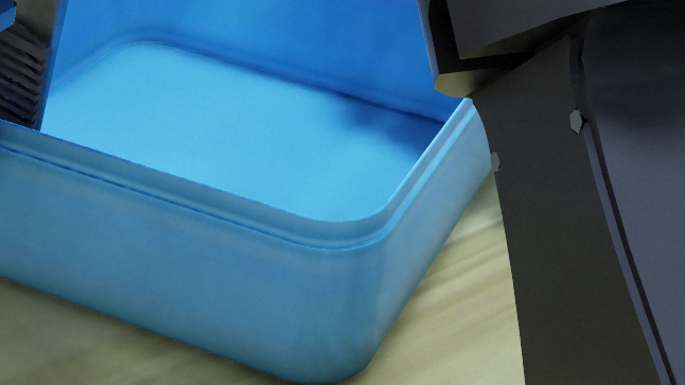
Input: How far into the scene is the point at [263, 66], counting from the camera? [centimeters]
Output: 54.5 cm.
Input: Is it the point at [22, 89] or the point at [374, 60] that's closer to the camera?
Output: The point at [22, 89].
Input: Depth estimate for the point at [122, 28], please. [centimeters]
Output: 54.9 cm.
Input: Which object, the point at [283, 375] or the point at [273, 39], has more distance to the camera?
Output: The point at [273, 39].
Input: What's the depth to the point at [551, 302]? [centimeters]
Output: 19.5 cm.
